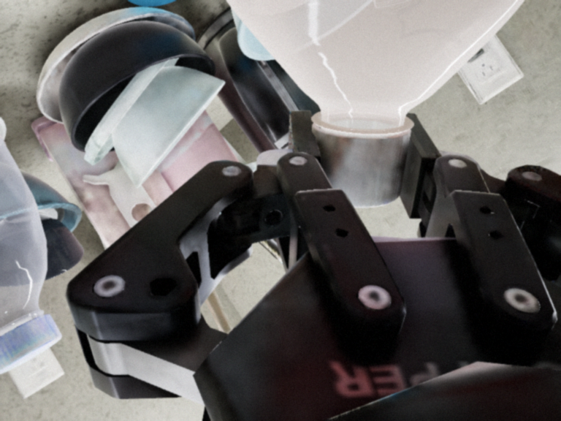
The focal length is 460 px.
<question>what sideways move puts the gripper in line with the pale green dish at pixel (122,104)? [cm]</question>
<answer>Left: 15.9 centimetres</answer>
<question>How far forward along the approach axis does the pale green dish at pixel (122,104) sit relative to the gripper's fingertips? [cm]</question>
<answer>23.2 centimetres</answer>
